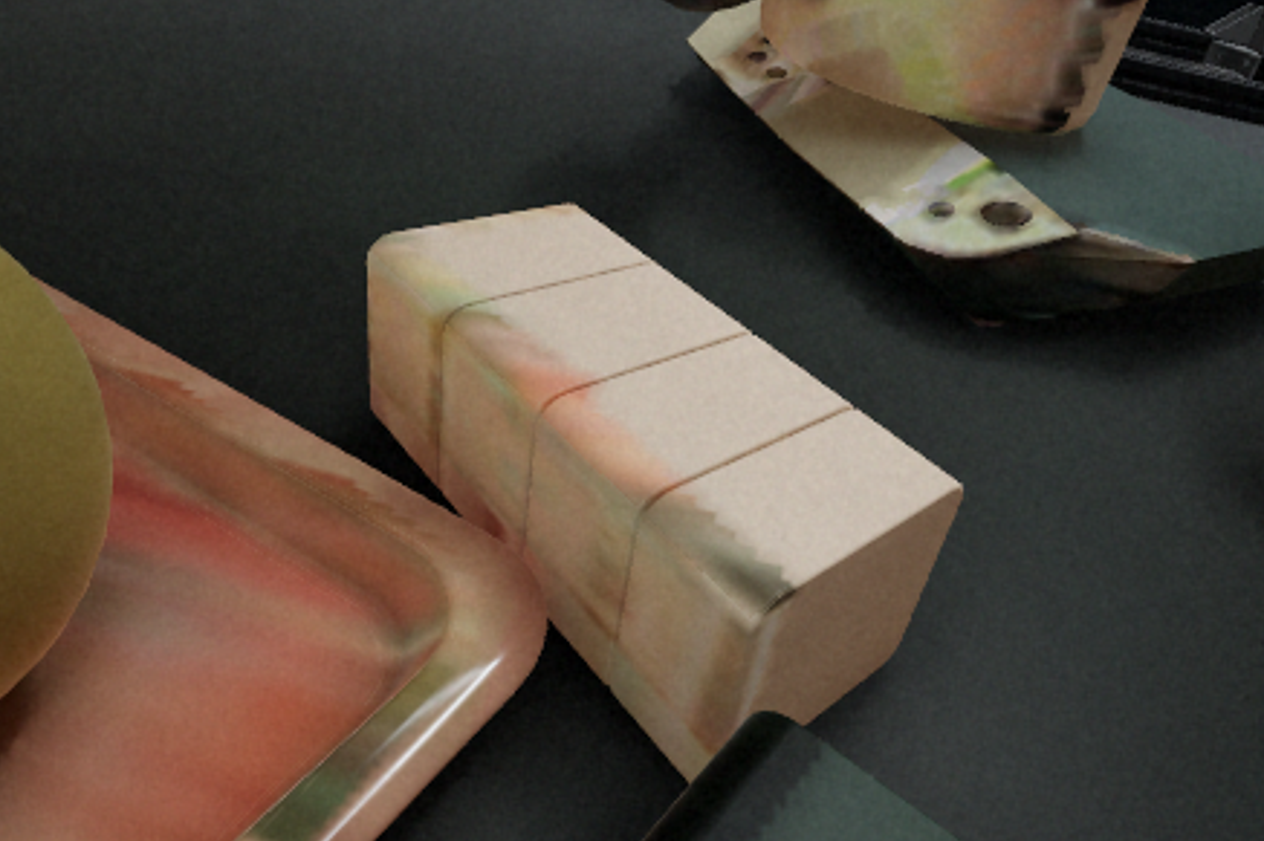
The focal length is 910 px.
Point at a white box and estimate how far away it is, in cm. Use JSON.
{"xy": [510, 354], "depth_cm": 12.3}
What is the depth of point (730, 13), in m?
0.36
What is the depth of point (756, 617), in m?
0.10
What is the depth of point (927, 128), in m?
0.27
